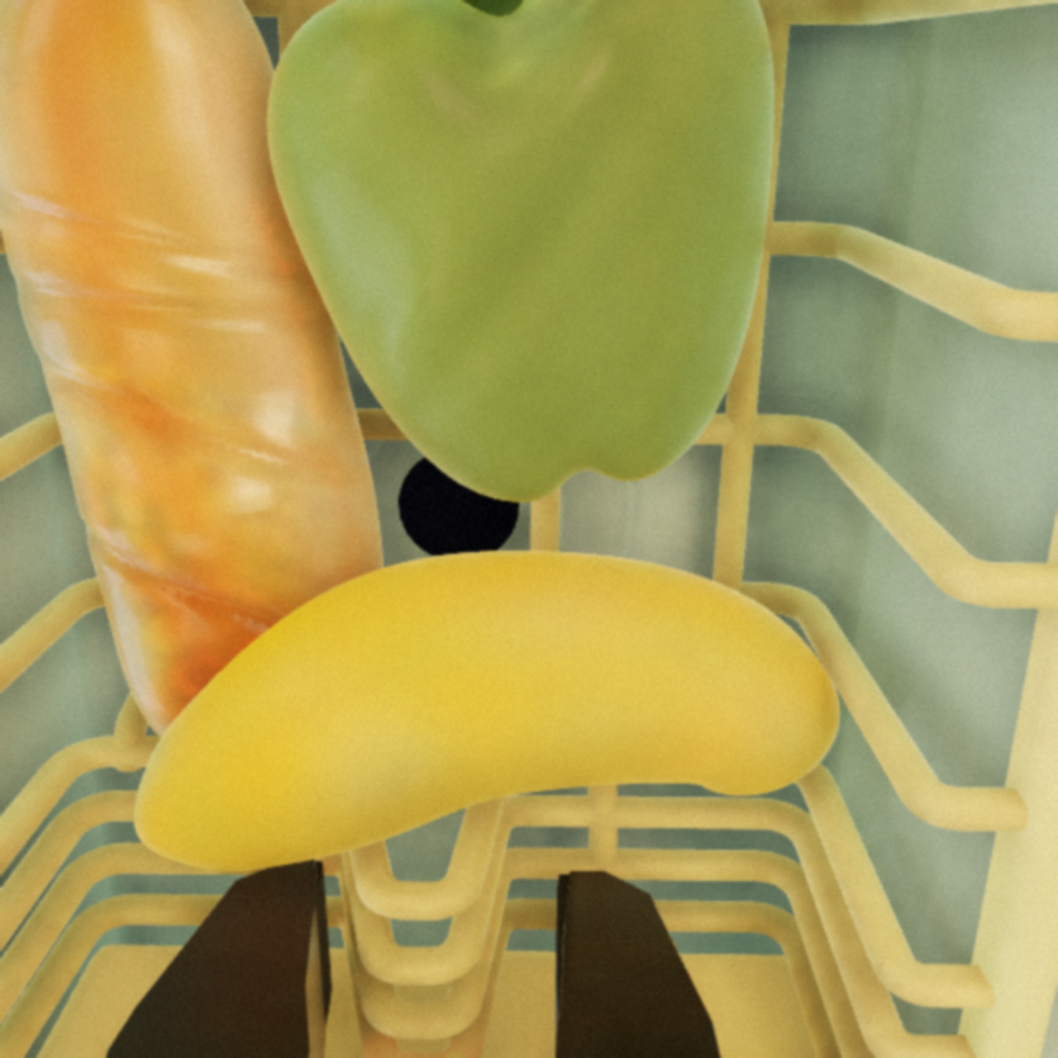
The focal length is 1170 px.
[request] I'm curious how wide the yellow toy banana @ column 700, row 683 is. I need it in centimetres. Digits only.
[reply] 2.7
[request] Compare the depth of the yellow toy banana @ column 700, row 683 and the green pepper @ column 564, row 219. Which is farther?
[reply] yellow toy banana
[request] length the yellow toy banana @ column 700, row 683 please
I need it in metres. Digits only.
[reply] 0.074
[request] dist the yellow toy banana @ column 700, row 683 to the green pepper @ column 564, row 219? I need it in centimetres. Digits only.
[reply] 5.5
